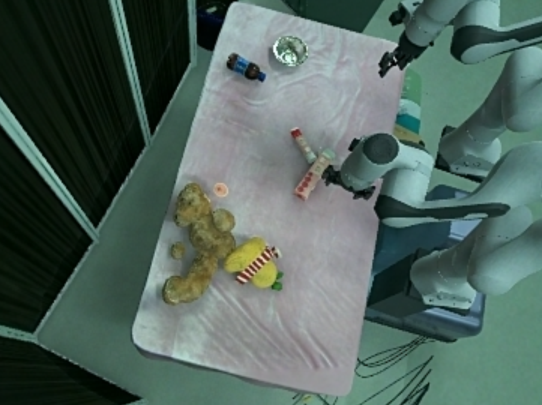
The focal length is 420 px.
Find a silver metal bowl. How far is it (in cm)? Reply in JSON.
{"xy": [289, 48], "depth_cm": 159.1}
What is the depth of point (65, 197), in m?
1.59
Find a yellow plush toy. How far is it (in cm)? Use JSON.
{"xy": [255, 266], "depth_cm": 127.4}
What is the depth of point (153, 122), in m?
2.15
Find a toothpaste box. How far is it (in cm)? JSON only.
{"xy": [305, 185], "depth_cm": 141.5}
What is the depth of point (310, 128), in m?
1.51
